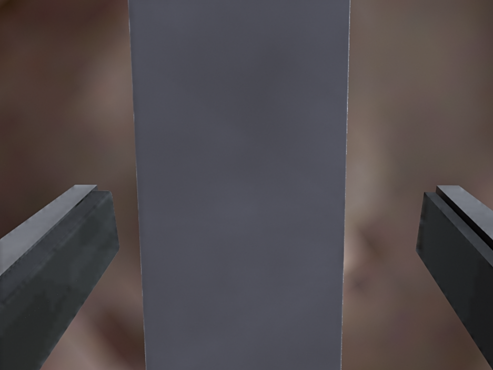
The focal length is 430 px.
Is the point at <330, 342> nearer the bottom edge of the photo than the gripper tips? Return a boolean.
True.
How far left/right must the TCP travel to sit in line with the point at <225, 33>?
0.7 cm to the left, approximately.
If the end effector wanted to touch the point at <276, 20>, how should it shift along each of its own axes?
The gripper should go 0.2 cm to the right, 3.5 cm up and 0.6 cm forward.
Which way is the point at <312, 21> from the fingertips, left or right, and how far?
0.8 cm to the right, more or less.
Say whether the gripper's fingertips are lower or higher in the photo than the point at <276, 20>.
In the photo, the gripper's fingertips appear lower than the point at <276, 20>.
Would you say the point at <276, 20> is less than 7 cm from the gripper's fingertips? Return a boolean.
true
